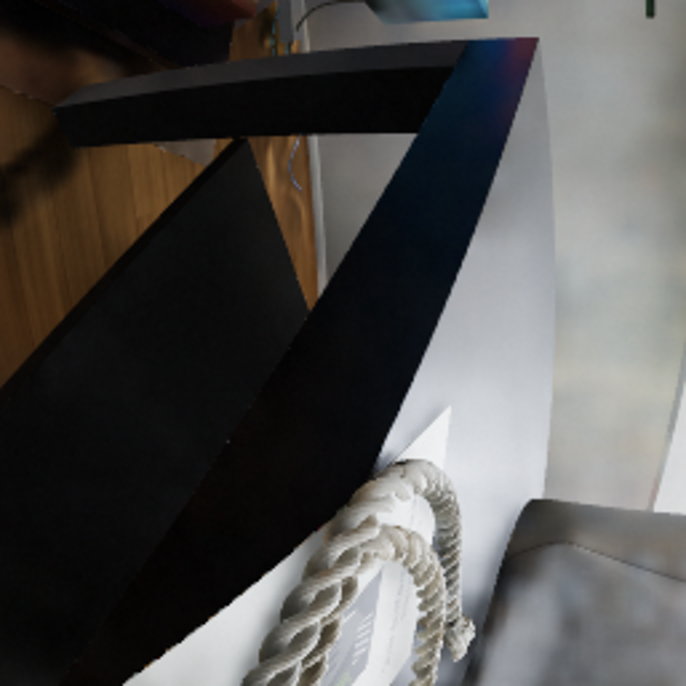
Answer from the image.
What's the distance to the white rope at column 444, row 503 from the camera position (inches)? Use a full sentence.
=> The z-distance from the camera to the white rope at column 444, row 503 is 8.8 inches.
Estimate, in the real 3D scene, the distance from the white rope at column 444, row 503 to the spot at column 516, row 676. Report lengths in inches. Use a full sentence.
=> As the crow flies, the white rope at column 444, row 503 to the spot at column 516, row 676 is 11.7 inches.
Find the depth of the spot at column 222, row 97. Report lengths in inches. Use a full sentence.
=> Along the camera's viewing axis, the spot at column 222, row 97 is 18.0 inches out.
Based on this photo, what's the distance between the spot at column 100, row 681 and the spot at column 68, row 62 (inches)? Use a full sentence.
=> The estimated distance from the spot at column 68, row 62 to the spot at column 100, row 681 is 23.2 inches.
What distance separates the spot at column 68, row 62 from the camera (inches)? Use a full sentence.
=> From the viewpoint of this photo, the spot at column 68, row 62 is 21.4 inches away.
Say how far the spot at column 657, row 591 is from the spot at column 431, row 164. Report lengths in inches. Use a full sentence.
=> The direct distance between the spot at column 657, row 591 and the spot at column 431, row 164 works out to 14.0 inches.
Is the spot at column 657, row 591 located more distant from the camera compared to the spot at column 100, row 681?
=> Yes.
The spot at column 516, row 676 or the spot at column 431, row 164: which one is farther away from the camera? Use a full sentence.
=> For the spot at column 516, row 676 versus the spot at column 431, row 164, the deeper object is the spot at column 516, row 676.
